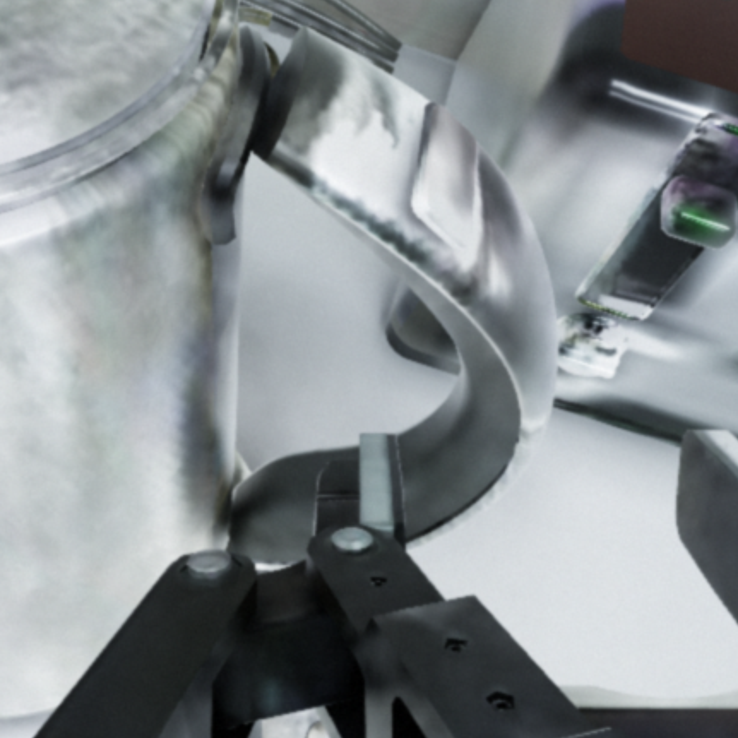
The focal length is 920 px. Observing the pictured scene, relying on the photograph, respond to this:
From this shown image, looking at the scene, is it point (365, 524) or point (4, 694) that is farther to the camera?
point (4, 694)

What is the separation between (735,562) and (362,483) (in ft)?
0.190

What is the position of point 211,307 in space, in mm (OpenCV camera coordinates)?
(-32, -12, 182)

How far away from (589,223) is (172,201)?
216 millimetres

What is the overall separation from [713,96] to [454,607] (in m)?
0.234

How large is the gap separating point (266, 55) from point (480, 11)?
389 mm

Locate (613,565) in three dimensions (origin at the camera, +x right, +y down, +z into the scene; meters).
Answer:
(0.102, 0.082, 0.398)

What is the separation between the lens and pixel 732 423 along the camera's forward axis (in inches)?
16.03

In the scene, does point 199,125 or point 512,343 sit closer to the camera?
point 199,125

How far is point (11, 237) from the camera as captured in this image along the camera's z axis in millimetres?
122

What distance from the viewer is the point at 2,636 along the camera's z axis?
0.227 meters

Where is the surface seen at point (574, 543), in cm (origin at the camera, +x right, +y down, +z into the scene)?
(8.6, 7.3, 39.9)

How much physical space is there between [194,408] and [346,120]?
7.8 cm

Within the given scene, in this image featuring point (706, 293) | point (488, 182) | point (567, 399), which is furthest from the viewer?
point (567, 399)

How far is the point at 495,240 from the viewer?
0.174 meters

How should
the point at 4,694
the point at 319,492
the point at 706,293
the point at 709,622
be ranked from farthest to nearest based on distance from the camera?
the point at 709,622 → the point at 706,293 → the point at 4,694 → the point at 319,492

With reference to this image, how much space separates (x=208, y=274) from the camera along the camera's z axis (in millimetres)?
172

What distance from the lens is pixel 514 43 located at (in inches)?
14.96

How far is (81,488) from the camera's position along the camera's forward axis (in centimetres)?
18.4

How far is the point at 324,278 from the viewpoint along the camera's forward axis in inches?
17.31

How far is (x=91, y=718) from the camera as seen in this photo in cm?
9.0

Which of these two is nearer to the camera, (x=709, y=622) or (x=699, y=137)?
(x=699, y=137)

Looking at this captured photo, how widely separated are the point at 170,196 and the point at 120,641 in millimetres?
69
